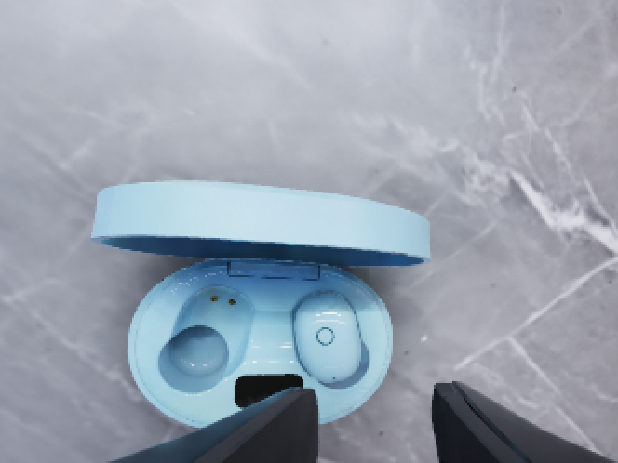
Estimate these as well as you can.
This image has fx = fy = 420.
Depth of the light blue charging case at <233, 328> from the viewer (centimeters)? 10.4 cm
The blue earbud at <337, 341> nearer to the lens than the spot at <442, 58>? yep
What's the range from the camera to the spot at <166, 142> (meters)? 0.114 m
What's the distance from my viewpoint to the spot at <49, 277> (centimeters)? 11.2 cm
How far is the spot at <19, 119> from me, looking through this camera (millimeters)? 111 mm
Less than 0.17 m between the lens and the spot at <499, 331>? yep
